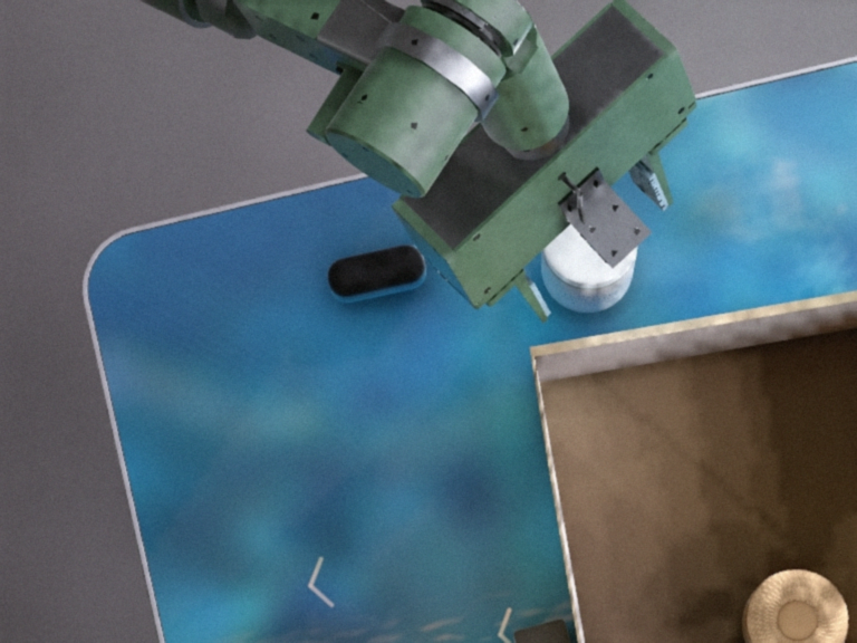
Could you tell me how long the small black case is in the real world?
I'd say 5 cm.
